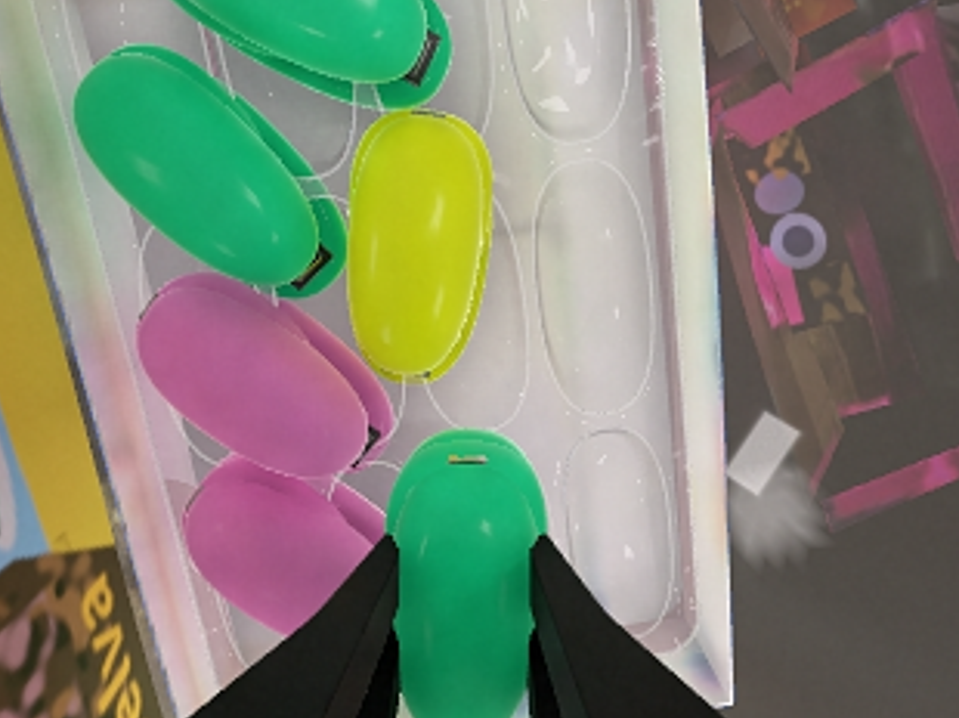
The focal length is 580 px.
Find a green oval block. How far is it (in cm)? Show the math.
Pixel: (456, 611)
Edges: (399, 586), (528, 586)
Apparent size = 528 − 399 = 129 px
Physical size ≈ 2.1 cm
Distance = focal length × physical size ÷ apparent size = 580 × 2.1 ÷ 129 = 9.4 cm
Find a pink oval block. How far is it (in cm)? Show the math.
Pixel: (230, 335)
Edges: (154, 297), (361, 452)
Apparent size = √((361 − 154)² + (452 − 297)²) = 259 px
Physical size ≈ 5.2 cm
Distance = focal length × physical size ÷ apparent size = 580 × 5.2 ÷ 259 = 11.6 cm
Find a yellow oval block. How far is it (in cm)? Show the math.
Pixel: (416, 218)
Edges: (419, 108), (419, 373)
Apparent size = 373 − 108 = 265 px
Physical size ≈ 5.3 cm
Distance = focal length × physical size ÷ apparent size = 580 × 5.3 ÷ 265 = 11.6 cm
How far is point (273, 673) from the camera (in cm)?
6.2
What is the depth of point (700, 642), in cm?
15.0
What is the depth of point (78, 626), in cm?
10.4
